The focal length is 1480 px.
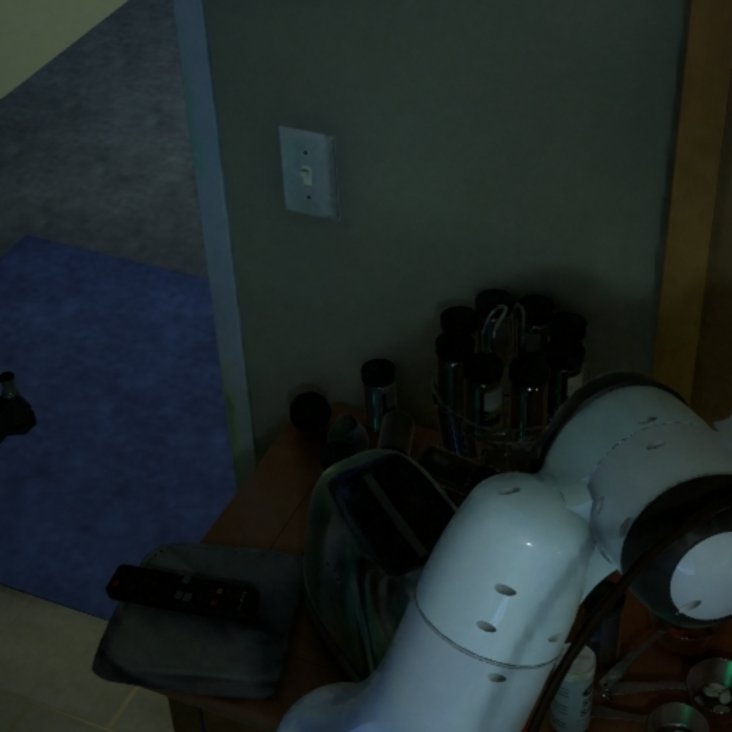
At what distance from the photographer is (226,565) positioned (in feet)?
5.520

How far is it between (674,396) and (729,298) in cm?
46.8

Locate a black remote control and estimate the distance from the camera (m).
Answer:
(226, 595), 1.617 m

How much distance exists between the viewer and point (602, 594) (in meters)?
1.518

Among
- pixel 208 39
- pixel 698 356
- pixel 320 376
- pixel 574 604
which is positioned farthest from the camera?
pixel 320 376

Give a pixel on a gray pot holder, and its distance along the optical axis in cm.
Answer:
(186, 644), 159.1 cm

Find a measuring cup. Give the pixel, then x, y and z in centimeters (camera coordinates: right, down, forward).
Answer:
(722, 672), at (36.6, 31.5, 151.8)

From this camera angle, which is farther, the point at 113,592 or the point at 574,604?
the point at 113,592

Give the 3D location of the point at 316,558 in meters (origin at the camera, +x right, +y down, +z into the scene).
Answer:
(-0.051, 0.200, 1.539)

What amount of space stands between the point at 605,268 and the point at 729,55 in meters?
0.330

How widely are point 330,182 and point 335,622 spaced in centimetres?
51.0

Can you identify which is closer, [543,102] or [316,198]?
[543,102]

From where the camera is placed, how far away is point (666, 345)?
154.7cm

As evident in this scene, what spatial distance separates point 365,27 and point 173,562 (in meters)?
0.634

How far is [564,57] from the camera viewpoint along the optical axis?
149.2 centimetres

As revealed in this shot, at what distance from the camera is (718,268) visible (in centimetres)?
147.6

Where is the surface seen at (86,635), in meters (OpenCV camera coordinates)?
(-0.525, 0.506, 2.780)

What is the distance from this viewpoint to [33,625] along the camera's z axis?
9.211 feet

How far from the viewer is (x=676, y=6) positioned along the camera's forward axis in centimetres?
140.9

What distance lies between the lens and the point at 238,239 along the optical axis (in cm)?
183.3
